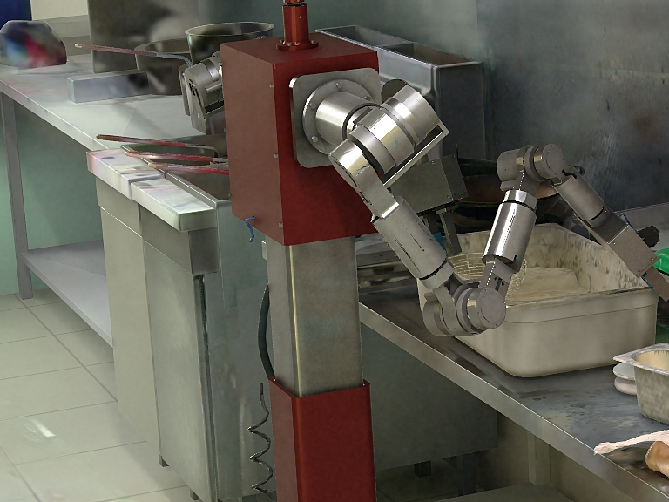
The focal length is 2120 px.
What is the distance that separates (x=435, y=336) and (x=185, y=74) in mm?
653

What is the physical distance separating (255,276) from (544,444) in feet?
2.540

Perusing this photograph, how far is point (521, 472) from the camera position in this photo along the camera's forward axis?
16.906 feet

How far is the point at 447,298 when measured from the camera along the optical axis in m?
3.140

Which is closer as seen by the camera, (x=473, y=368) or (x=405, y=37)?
(x=473, y=368)

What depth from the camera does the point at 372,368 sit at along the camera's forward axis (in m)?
5.022

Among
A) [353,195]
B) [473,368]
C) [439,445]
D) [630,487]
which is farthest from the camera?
[439,445]

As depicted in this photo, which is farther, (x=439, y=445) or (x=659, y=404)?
(x=439, y=445)

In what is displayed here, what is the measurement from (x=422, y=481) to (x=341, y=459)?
2019mm

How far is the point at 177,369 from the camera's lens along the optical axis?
505.2 centimetres

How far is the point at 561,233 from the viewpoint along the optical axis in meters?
3.993

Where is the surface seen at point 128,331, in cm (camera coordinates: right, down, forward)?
(-53.1, 20.8, 546.5)

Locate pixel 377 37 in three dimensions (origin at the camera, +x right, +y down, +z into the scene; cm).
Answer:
(11.3, -55.8, 555.2)

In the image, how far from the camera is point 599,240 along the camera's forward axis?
3296 mm

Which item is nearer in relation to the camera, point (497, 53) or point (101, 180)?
point (497, 53)

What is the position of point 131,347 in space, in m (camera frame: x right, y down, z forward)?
(-0.520, 0.247, 5.453)

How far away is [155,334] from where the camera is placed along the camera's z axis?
5.198 metres

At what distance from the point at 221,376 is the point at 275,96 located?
1.735m

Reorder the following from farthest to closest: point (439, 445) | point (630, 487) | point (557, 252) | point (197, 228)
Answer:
1. point (439, 445)
2. point (197, 228)
3. point (557, 252)
4. point (630, 487)

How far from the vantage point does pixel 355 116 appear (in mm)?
3102

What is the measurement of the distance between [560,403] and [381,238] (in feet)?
3.594

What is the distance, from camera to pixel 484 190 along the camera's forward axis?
4297 mm

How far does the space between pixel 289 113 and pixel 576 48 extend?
1.444 metres
